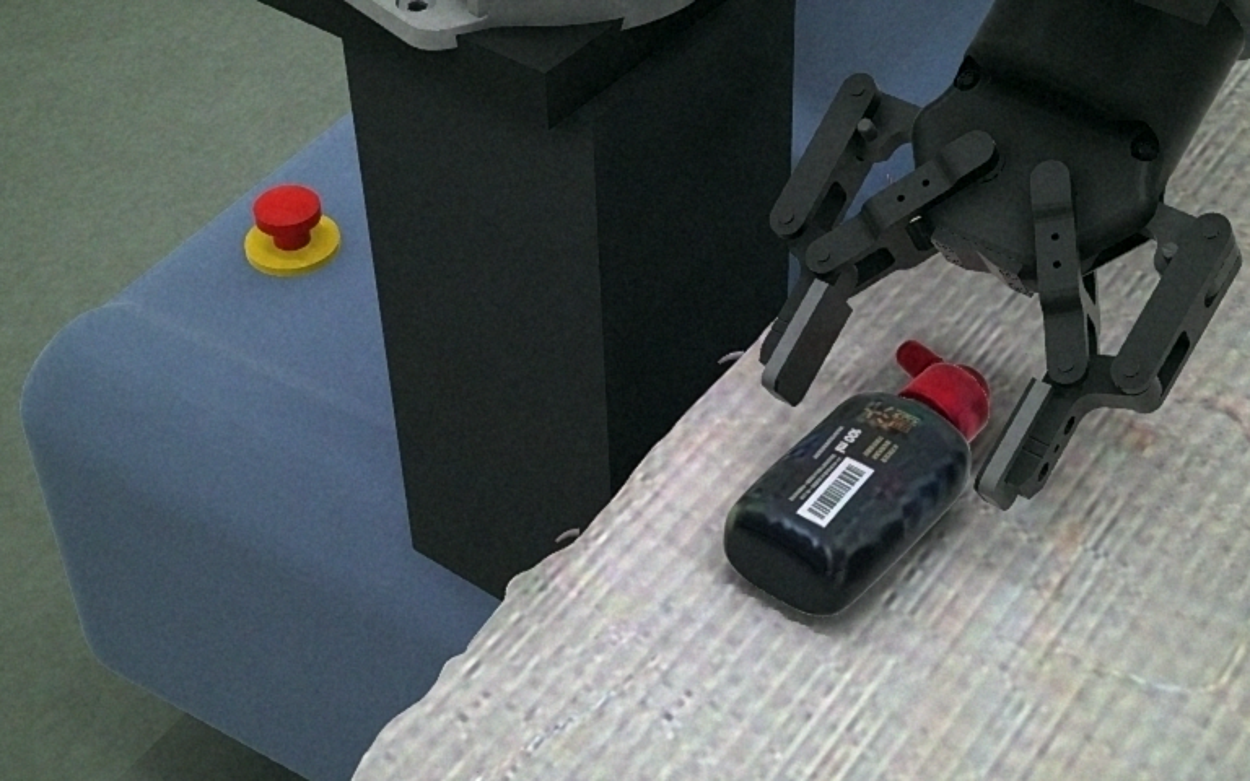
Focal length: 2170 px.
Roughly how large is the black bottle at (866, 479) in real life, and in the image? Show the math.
Actual size: about 8.1 cm
Edges: (758, 588), (935, 411)
Size in the image = sqrt((935 - 758)^2 + (588 - 411)^2) = 250 px
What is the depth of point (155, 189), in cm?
202.7
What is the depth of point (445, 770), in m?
0.62
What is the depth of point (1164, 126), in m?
0.65
